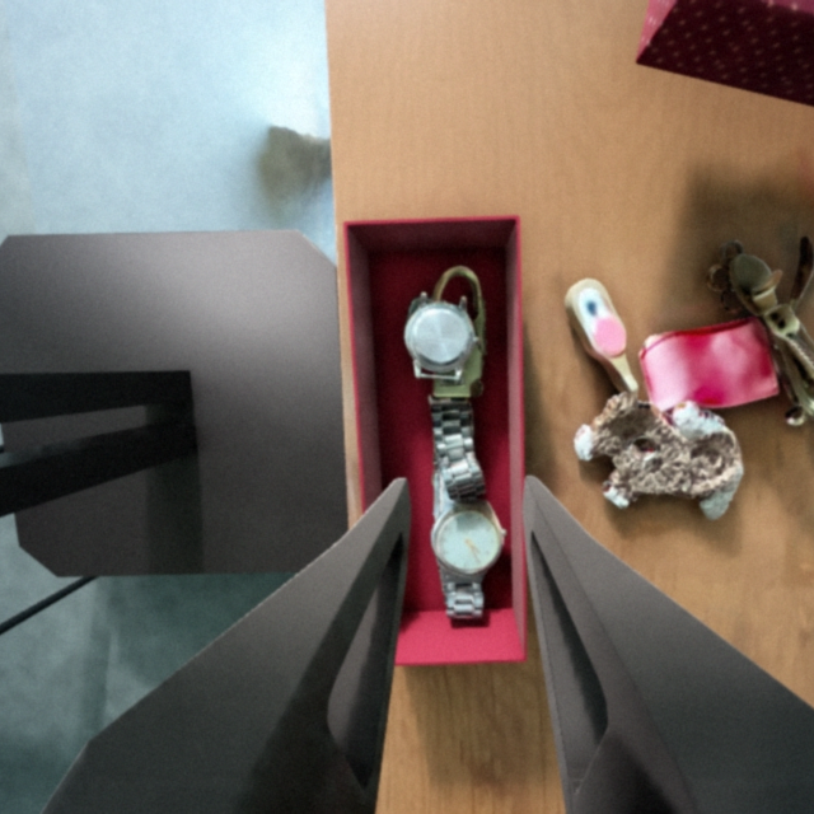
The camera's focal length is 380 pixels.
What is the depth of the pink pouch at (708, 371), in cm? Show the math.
Actual size: about 3.6 cm
Edge pixels: (700, 328), (715, 408)
Apparent size = sqrt((715 - 700)^2 + (408 - 328)^2) = 81 px
Distance = focal length * actual size / apparent size = 380 * 3.6 / 81 = 16.9 cm
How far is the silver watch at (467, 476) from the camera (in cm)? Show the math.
Actual size: about 9.9 cm
Edge pixels: (466, 398), (470, 618)
Apparent size = sqrt((470 - 466)^2 + (618 - 398)^2) = 220 px
Distance = focal length * actual size / apparent size = 380 * 9.9 / 220 = 17.1 cm
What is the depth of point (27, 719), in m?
1.003
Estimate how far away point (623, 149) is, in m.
0.167
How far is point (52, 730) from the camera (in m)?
1.008
